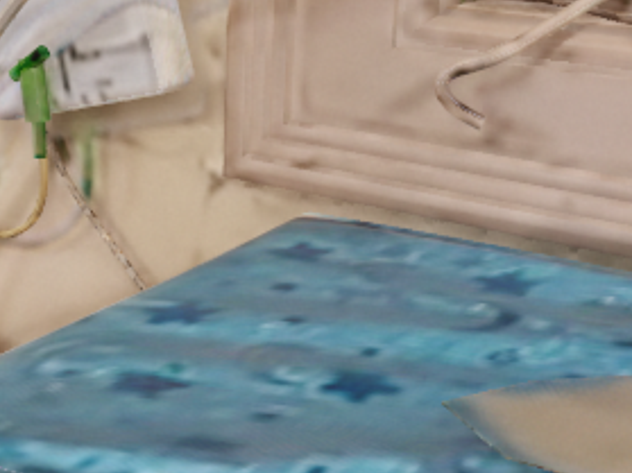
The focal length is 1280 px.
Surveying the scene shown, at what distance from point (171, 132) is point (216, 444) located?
0.771 ft

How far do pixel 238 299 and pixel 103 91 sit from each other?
0.135 metres

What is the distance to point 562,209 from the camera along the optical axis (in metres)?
0.419

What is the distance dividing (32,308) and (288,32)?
18.3cm

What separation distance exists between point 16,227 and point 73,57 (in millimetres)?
88

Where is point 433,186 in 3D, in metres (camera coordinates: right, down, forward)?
(0.041, -0.017, 0.440)

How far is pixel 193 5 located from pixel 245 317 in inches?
6.53

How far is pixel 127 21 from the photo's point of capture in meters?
0.457

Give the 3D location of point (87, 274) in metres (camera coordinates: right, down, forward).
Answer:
(-0.096, 0.016, 0.535)

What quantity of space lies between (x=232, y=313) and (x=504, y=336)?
76 mm

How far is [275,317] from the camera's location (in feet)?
1.171

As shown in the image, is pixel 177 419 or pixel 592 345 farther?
pixel 592 345

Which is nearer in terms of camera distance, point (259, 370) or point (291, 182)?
point (259, 370)

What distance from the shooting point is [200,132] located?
49.0cm

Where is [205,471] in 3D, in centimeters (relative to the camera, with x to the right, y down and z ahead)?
(-2.3, 4.9, 26.8)

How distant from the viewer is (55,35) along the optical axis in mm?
474

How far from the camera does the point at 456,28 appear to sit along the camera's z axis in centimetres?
43.4

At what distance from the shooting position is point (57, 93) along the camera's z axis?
481 mm

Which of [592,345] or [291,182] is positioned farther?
[291,182]

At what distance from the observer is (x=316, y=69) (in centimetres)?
45.7

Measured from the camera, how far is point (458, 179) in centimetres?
43.4

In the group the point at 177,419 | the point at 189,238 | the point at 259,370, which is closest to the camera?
the point at 177,419

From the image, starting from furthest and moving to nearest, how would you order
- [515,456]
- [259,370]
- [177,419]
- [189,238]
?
[189,238] > [259,370] > [177,419] > [515,456]
